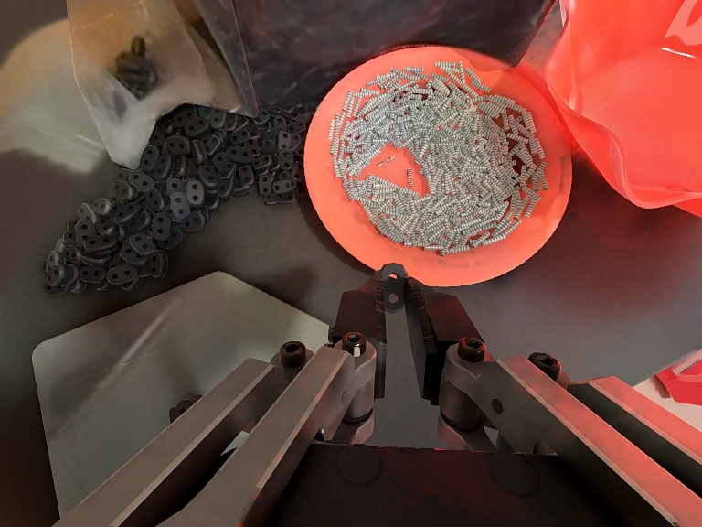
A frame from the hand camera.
> What's the depth of the orange dish near (325, 184) in this frame? (in cm)
~22.9 cm
> Looking at this photo, what's the depth of pixel (362, 287)? (in cm)
~10.4 cm
> Estimate the camera's range to pixel (433, 359). (in cm)
~7.3 cm
> What's the depth of pixel (647, 102) in this frame? (in cm)
~23.8 cm
> Is the camera more than 10 cm away from pixel (424, 251)? Yes or no?
yes
> please estimate depth for pixel (129, 428)
(in cm)
~22.3 cm
